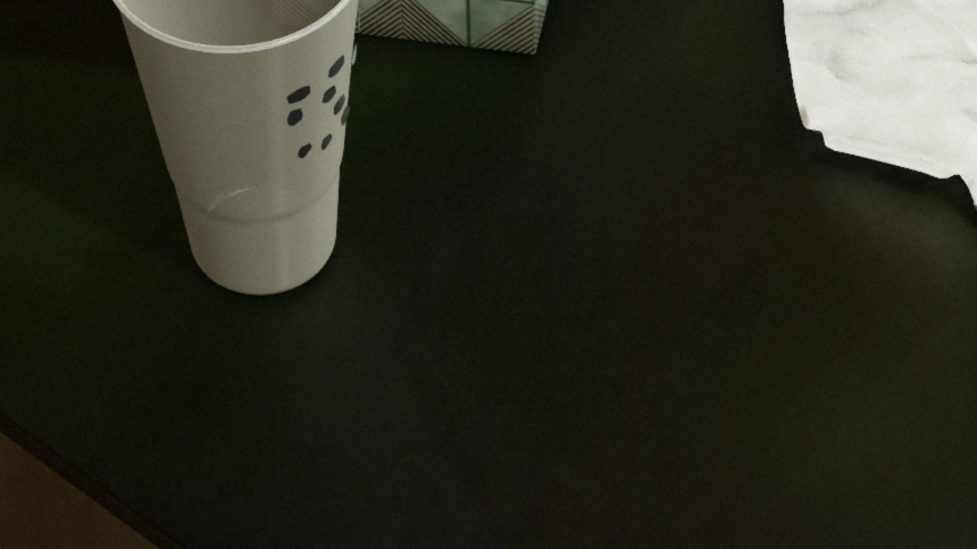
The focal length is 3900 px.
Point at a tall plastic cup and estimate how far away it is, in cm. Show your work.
Location: (216, 60)
Endpoints: (149, 106), (354, 39)
Size in pixels = √((354 − 149)² + (106 − 39)²) = 216 px
Physical size ≈ 8.3 cm
Distance = focal length × physical size / size in pixels = 3900 × 8.3 / 216 = 149.9 cm
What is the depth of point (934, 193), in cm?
157.0
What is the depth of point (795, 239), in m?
1.557
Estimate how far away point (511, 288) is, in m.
1.546
